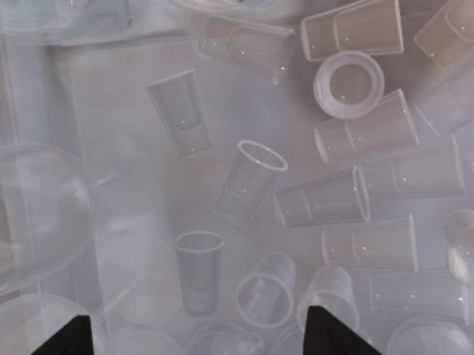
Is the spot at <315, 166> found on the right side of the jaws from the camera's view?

yes

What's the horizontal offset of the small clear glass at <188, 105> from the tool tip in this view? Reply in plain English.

Taken left-right from the claw, the small clear glass at <188, 105> is located 0.007 metres left.

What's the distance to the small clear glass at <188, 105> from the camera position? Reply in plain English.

The photo places the small clear glass at <188, 105> at a depth of 0.295 metres.

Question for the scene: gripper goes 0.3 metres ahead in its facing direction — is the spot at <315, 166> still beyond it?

no

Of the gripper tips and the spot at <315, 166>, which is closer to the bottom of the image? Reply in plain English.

The gripper tips are closer to the bottom edge than the spot at <315, 166>.

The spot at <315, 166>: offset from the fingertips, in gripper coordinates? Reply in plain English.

Using the gripper's own axes, the move from the fingertips to the spot at <315, 166> is 0.073 metres right, 0.044 metres down and 0.193 metres forward.

